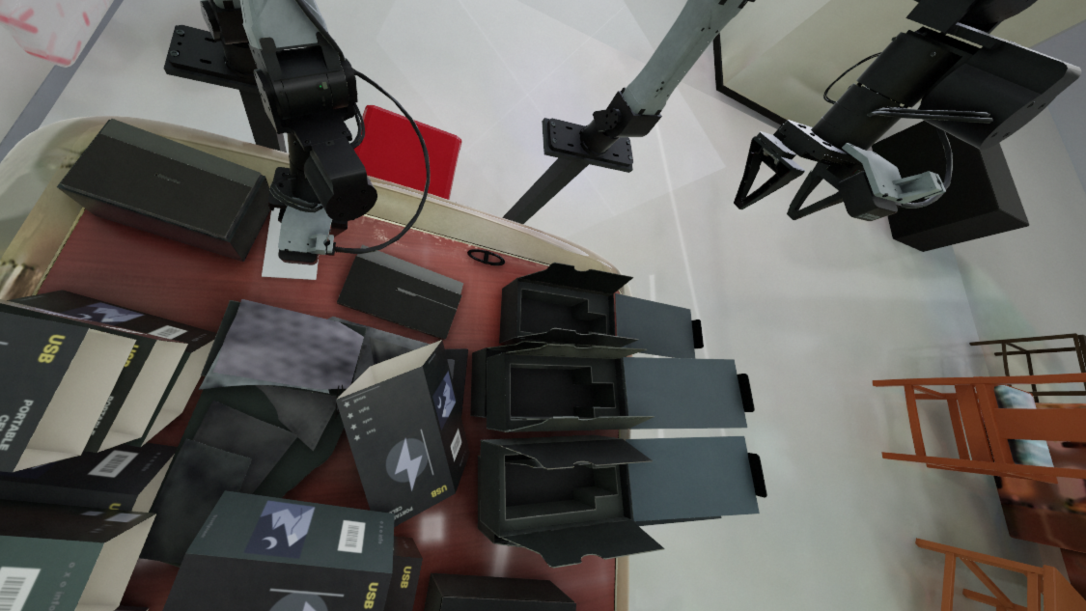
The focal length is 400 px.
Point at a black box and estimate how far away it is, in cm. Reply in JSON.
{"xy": [572, 502], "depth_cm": 53.1}
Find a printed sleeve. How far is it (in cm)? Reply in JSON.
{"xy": [380, 416], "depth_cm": 45.7}
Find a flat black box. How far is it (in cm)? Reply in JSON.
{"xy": [395, 288], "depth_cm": 59.4}
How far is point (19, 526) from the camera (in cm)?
31.6
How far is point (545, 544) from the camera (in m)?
0.430
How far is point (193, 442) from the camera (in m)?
0.436
